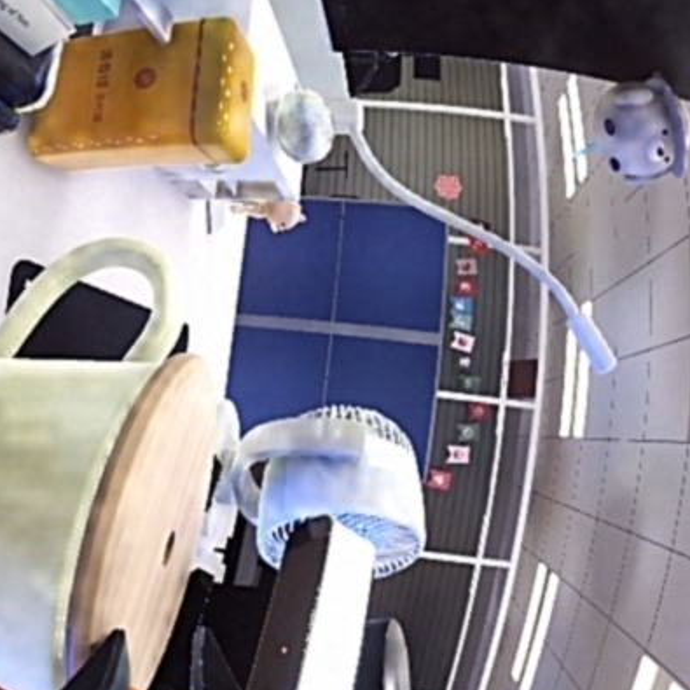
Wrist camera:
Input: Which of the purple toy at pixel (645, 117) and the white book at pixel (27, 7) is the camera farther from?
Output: purple toy
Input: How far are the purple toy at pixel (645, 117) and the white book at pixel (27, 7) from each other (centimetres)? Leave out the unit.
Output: 35.0
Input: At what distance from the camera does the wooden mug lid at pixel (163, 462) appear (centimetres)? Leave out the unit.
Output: 11.0
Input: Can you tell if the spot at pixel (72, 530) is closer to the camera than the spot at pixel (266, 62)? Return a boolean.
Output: true
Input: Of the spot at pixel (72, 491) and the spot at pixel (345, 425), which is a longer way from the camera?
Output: spot at pixel (345, 425)
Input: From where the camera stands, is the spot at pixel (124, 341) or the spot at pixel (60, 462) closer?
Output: spot at pixel (60, 462)
